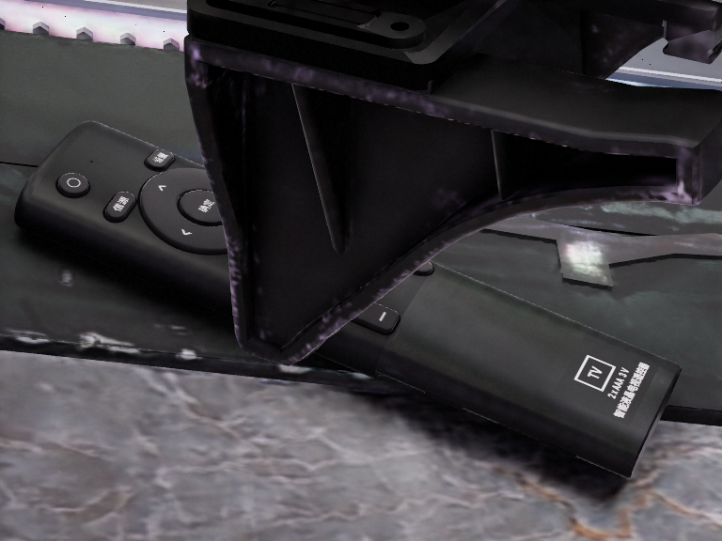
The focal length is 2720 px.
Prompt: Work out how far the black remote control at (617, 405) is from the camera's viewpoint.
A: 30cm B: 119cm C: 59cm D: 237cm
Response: C

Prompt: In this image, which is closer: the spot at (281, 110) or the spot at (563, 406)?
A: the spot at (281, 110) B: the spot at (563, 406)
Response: A

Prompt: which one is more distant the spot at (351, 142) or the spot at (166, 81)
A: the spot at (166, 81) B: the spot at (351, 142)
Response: A

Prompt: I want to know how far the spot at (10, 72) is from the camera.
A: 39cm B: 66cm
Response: B

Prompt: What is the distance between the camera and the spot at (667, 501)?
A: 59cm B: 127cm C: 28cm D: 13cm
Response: A

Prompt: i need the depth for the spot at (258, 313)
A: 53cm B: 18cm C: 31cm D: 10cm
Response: A

